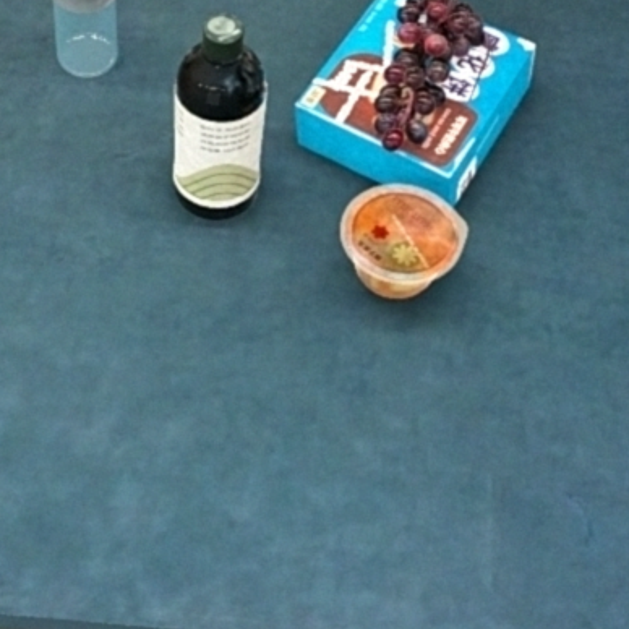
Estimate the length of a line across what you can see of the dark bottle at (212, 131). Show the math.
Real span ~ 6.5 cm
Edges: (175, 129), (262, 135)
Span in pixels = sqrt((262 - 175)**2 + (135 - 129)**2) = 87 px
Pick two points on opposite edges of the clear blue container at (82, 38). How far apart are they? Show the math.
Real span ~ 5.1 cm
Edges: (55, 40), (116, 37)
Span in pixels = sqrt((116 - 55)**2 + (40 - 37)**2) = 61 px
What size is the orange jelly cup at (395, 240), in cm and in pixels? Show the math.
Real span ~ 8.6 cm
Edges: (360, 276), (439, 197)
Span in pixels = sqrt((439 - 360)**2 + (276 - 197)**2) = 112 px
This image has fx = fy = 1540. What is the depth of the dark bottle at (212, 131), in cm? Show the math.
Distance from the camera = focal length * real span / span in pixels = 1540 * 6.5 / 87 = 115.1 cm
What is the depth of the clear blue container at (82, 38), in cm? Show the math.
Distance from the camera = focal length * real span / span in pixels = 1540 * 5.1 / 61 = 128.8 cm
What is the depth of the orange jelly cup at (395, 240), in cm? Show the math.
Distance from the camera = focal length * real span / span in pixels = 1540 * 8.6 / 112 = 118.2 cm
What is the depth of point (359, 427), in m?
1.11
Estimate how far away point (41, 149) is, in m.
1.25
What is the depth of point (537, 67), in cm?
131.6
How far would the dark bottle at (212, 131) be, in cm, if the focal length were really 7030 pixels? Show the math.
Distance from the camera = focal length * real span / span in pixels = 7030 * 6.5 / 87 = 525.2 cm
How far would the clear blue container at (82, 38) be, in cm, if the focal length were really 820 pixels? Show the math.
Distance from the camera = focal length * real span / span in pixels = 820 * 5.1 / 61 = 68.6 cm
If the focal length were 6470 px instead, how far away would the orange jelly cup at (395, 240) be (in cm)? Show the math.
Distance from the camera = focal length * real span / span in pixels = 6470 * 8.6 / 112 = 496.8 cm
